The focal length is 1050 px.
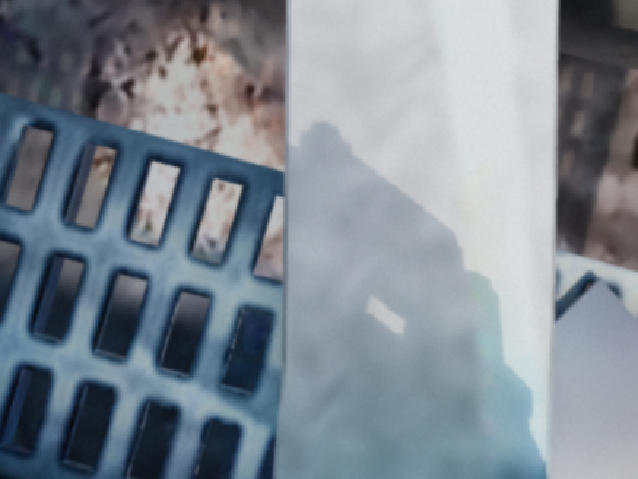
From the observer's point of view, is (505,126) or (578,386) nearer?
(505,126)

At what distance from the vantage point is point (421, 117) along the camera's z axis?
8.92 inches

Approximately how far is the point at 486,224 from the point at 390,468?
5.6cm

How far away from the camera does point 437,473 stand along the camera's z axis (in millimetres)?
222

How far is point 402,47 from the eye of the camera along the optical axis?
22.7cm

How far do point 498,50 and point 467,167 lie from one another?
0.026 meters

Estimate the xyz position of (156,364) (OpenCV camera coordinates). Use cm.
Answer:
(-4.9, 3.8, 32.0)

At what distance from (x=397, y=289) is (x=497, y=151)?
37 millimetres

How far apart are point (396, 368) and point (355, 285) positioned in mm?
20

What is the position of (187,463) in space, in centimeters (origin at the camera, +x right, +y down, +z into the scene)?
(-4.0, 6.8, 32.0)

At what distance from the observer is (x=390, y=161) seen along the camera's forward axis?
0.226m

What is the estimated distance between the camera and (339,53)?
22.8 centimetres

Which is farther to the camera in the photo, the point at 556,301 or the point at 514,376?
the point at 556,301

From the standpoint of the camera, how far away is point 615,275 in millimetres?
315

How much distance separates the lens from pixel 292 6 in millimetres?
229

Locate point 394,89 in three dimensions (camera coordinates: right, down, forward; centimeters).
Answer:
(1.6, -3.2, 22.7)

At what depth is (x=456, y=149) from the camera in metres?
0.226

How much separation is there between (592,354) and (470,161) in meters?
0.111

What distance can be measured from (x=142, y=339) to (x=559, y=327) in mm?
126

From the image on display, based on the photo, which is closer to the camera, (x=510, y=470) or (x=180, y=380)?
(x=510, y=470)

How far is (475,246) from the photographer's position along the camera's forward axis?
0.736 feet
